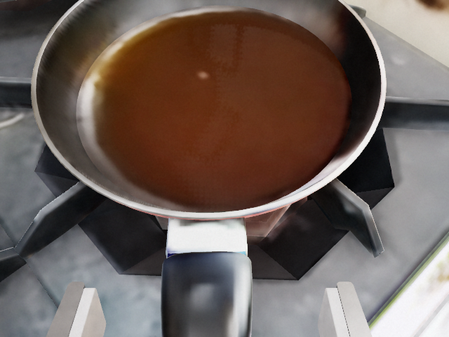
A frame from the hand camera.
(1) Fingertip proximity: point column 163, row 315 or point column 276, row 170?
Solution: point column 163, row 315
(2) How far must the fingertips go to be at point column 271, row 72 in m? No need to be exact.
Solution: approximately 0.17m
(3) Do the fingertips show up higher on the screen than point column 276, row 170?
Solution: no
